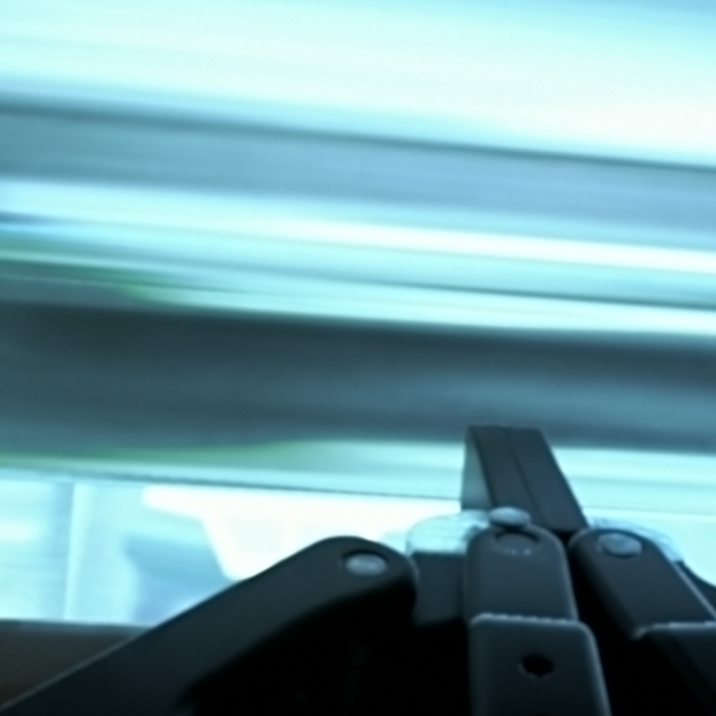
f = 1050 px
Prompt: Depth estimate for point (x=672, y=633), please. (Unit: cm)
Response: About 10.1 cm from the camera.

Prompt: Estimate the distance from the camera to point (x=20, y=700). (Unit: cm)
Response: Maybe 9.3 cm.

Prompt: Now determine: point (x=4, y=622) or point (x=673, y=669), which is farther from the camera?
Response: Point (x=4, y=622), by depth.

Prompt: In this picture, how far from the camera is point (x=589, y=617) (cm)?
Response: Roughly 11.8 cm from the viewpoint.

